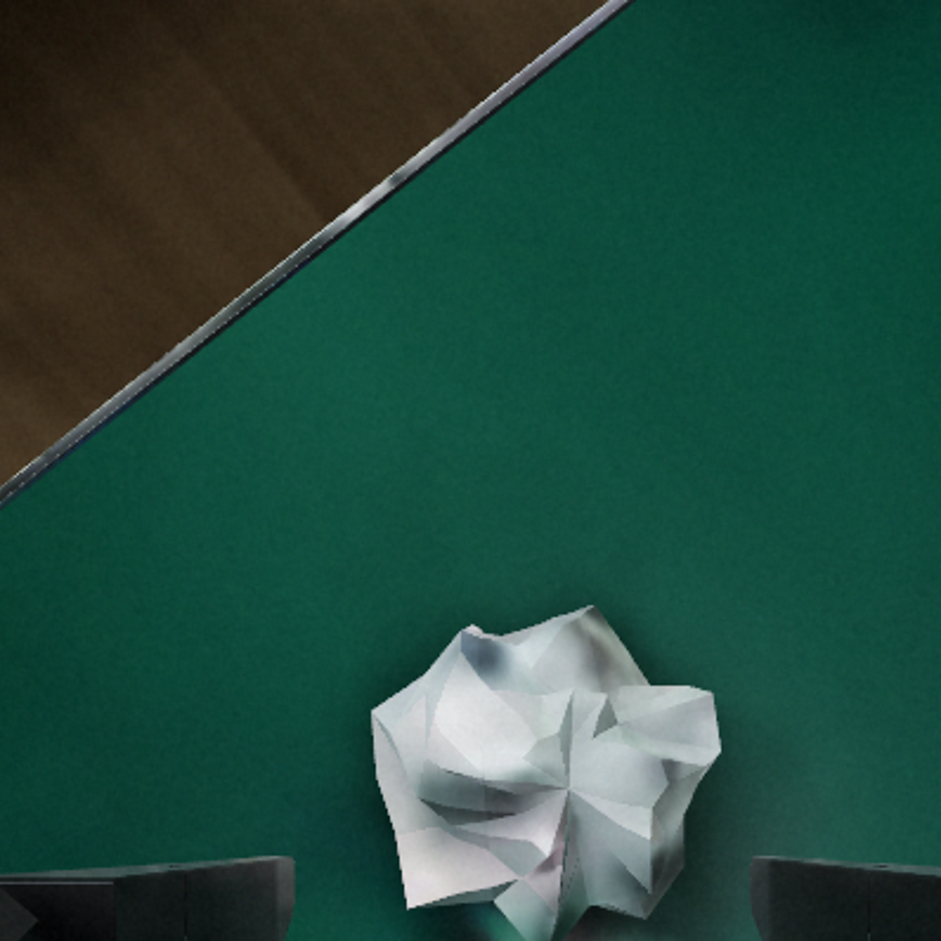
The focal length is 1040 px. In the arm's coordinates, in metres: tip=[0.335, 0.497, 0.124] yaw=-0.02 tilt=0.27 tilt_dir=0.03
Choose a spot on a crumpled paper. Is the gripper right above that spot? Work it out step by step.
Crumpled paper: at (559, 819)
Spot straight below the gripper: (468, 800)
Offset right in the image ~ 0.020 m
Offset up in the image ~ -0.005 m
Image right, in the arm's axes = (cos(yaw), sin(yaw)) = (cos(-0.02), sin(-0.02)) = (1.000, -0.020)
Image up, in the arm's axes = (-sin(yaw), cos(yaw)) = (0.020, 1.000)
Move = offset right * image right + offset up * image up = 0.020 * (1.000, -0.020) + (-0.005) * (0.020, 1.000) = (0.020, -0.005) m
Goal = tip + move = (0.335, 0.497) + (0.020, -0.005) = (0.355, 0.492) m
Length of the move = sqrt(0.020**2 + (-0.005)**2) = 0.021 m
Lined up (within 0.02 m)? 0.021 >= 0.02, so no
